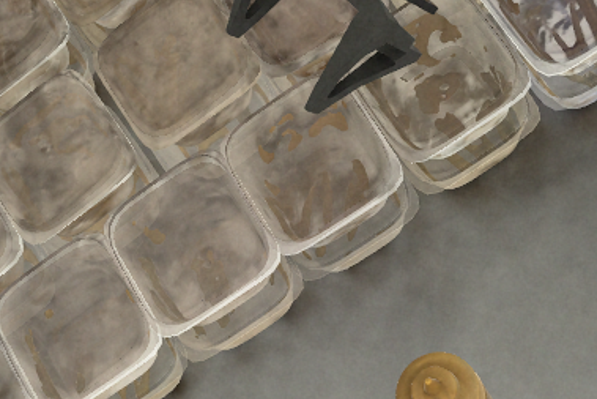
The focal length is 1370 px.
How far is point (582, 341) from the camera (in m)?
1.071
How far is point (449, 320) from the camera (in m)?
1.108
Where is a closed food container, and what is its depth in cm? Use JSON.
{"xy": [81, 333], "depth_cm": 106.4}
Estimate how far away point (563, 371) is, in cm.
106.7
